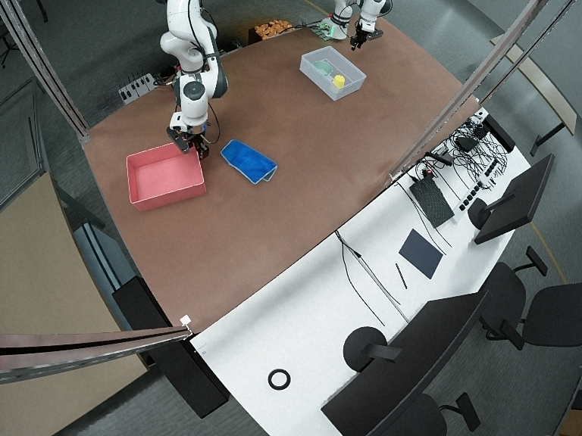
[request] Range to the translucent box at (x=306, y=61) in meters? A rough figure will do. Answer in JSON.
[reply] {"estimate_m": 1.4}
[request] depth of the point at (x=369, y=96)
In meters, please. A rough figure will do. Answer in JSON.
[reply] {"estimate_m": 1.5}
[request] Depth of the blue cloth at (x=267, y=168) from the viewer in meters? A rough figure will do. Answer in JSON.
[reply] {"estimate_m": 1.3}
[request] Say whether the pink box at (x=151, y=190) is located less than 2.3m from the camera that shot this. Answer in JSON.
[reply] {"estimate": true}
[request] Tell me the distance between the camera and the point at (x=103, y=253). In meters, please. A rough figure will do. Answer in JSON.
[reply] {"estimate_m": 1.3}
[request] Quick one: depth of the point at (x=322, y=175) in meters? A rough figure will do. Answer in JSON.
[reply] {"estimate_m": 1.3}
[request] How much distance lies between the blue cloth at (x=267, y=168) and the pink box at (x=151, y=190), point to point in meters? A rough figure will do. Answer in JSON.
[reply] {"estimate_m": 0.5}
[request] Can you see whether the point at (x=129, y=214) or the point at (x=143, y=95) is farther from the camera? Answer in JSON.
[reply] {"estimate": "point at (x=143, y=95)"}
